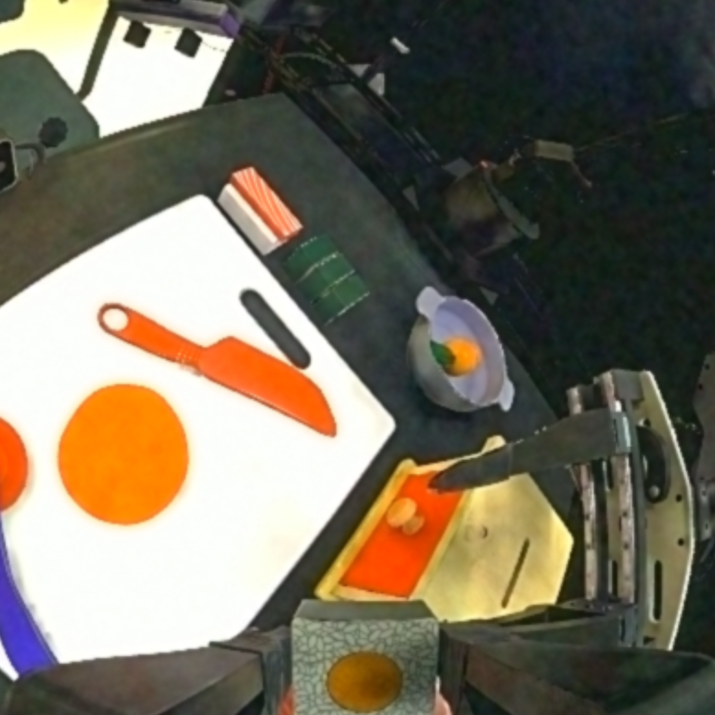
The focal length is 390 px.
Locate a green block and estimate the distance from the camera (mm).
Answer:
(320, 249), 331 mm

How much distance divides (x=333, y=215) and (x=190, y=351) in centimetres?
23.2

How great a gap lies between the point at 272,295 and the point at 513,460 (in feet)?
0.807

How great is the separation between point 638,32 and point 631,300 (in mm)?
448

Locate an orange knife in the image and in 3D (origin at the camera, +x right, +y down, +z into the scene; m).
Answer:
(260, 372), at (-0.073, 0.011, 0.289)

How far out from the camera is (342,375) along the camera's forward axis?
0.339 metres

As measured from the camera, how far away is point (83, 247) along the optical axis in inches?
9.46

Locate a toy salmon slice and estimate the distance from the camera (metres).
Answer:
[285, 228], 0.321 metres

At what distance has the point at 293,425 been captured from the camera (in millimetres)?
295

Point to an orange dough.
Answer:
[127,423]

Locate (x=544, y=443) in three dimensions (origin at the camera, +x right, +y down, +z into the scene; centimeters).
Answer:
(7.1, 3.2, 13.4)

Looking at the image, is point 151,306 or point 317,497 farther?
point 317,497

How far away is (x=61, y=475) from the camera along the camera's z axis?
18.1 centimetres

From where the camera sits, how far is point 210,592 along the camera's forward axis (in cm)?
21.4

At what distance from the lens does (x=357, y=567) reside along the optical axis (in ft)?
0.876

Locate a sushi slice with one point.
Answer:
[392, 642]

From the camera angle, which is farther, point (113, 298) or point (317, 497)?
point (317, 497)

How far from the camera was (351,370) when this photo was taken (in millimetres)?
347

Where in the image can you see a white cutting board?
(142, 594)

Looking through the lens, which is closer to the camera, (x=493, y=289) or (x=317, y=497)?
(x=317, y=497)

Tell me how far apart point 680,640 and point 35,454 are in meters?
0.600

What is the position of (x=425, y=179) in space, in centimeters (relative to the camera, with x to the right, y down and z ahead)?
(9.1, -23.9, 48.6)

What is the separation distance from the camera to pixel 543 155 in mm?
373
